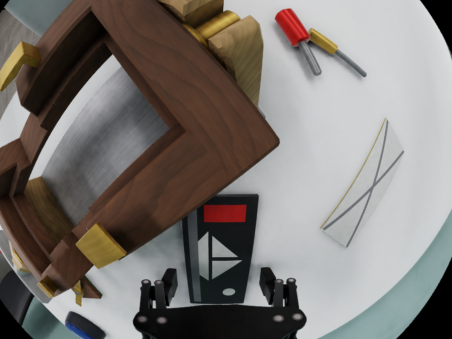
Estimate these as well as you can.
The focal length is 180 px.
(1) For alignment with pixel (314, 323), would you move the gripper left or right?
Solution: right
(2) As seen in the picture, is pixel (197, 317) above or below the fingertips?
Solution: below
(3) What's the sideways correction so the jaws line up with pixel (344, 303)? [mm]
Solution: right: 196 mm
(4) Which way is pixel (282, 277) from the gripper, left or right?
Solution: right
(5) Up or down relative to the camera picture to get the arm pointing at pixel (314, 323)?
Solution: down
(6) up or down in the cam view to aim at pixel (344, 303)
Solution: down
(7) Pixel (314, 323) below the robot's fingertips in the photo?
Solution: yes
